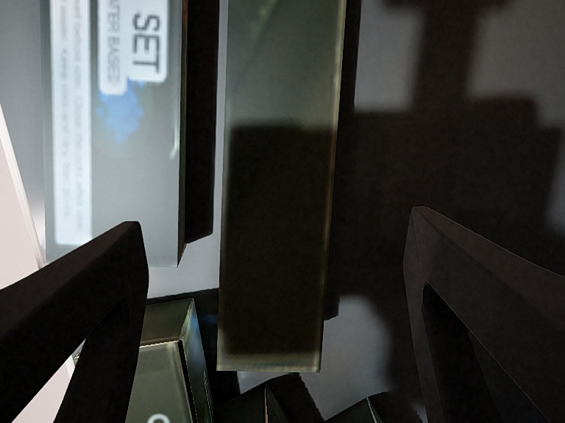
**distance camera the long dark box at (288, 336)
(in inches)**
7.3 inches from the camera.

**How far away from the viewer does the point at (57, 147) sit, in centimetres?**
Estimated at 17.6 centimetres.

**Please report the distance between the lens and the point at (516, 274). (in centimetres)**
6.5 centimetres from the camera.

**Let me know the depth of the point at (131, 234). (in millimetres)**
96 millimetres, roughly.

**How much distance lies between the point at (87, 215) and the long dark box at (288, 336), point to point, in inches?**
It's about 3.0 inches.

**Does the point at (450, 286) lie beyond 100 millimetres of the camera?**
no

